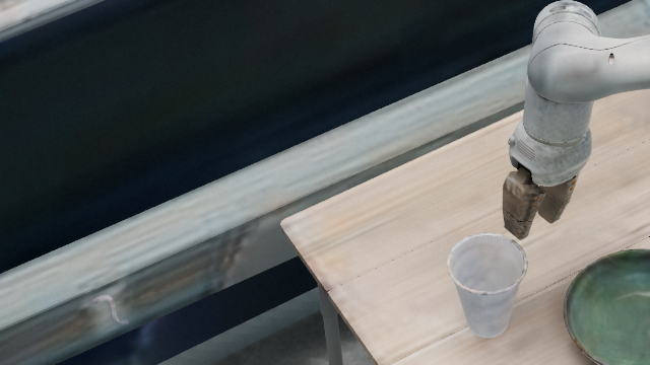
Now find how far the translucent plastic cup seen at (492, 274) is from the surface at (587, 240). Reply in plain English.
0.18 m
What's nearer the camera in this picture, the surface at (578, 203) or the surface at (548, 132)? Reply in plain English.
The nearer one is the surface at (548, 132).
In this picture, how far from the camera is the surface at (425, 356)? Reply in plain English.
The surface at (425, 356) sits about 2.19 m away.
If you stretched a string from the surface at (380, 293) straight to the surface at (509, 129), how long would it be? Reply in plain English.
Roughly 0.35 m.
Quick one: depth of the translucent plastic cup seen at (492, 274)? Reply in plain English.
Close to 2.20 m.
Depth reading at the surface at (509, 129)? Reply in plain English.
The surface at (509, 129) sits about 2.46 m away.
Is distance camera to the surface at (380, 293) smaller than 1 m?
no
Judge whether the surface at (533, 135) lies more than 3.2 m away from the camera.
no
